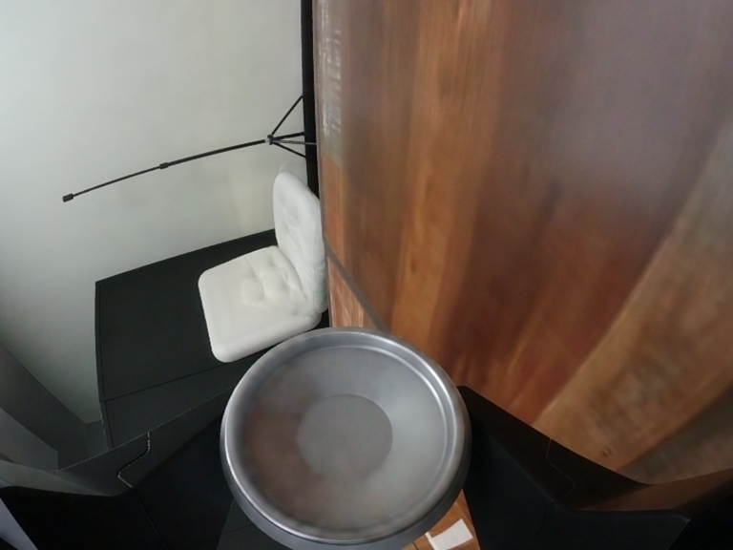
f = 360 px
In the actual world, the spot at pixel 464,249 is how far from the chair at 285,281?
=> Close to 183.4 cm.
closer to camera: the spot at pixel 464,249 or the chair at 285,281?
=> Going with the spot at pixel 464,249.
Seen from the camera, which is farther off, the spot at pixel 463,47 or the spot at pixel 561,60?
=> The spot at pixel 463,47 sits farther back.
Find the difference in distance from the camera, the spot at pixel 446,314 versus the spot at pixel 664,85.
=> It's 16.2 cm farther away.
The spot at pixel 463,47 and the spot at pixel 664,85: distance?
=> Approximately 9.6 cm.
